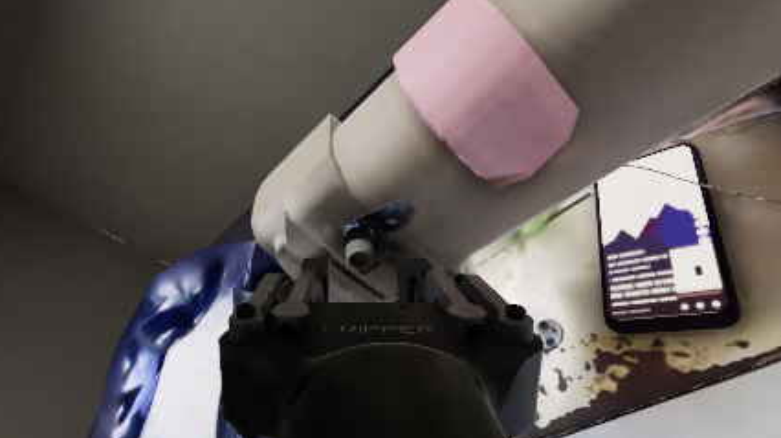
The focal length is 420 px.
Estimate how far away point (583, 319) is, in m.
0.34
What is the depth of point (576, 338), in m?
0.34
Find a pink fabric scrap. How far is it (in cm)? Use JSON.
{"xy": [492, 132], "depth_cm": 19.0}
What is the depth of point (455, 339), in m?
0.12
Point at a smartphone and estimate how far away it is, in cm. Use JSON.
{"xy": [659, 226], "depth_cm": 32.5}
